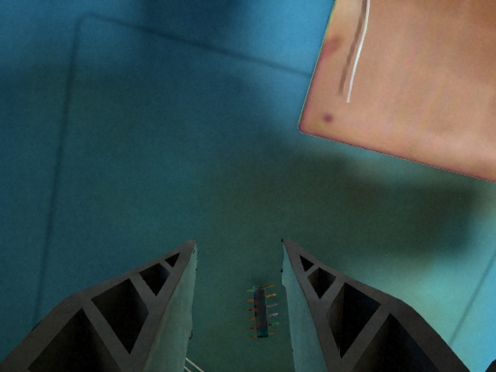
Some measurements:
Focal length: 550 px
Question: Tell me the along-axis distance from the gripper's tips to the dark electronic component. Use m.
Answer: 0.020 m

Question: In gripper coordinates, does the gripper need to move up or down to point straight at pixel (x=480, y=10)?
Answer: up

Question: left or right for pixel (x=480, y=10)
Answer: right

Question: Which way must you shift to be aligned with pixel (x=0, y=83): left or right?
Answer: left

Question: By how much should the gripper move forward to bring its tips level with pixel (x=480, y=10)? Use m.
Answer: 0.020 m

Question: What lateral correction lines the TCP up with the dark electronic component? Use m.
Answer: right by 0.006 m

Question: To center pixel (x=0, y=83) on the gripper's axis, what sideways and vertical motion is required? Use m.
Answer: left by 0.058 m, up by 0.039 m

